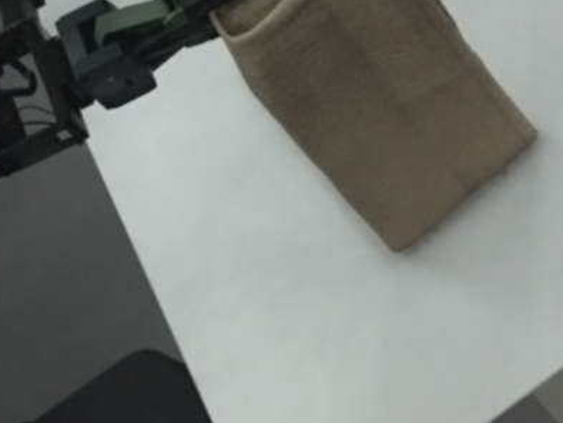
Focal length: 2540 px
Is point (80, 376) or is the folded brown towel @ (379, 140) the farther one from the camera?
That would be point (80, 376).
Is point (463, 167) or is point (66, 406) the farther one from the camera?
That would be point (66, 406).
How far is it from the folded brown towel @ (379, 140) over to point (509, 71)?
They're about 0.27 m apart.
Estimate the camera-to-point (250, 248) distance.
It's 2.42 m away.
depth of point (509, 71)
About 2.36 m from the camera.
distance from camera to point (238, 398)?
I'd estimate 2.30 m.
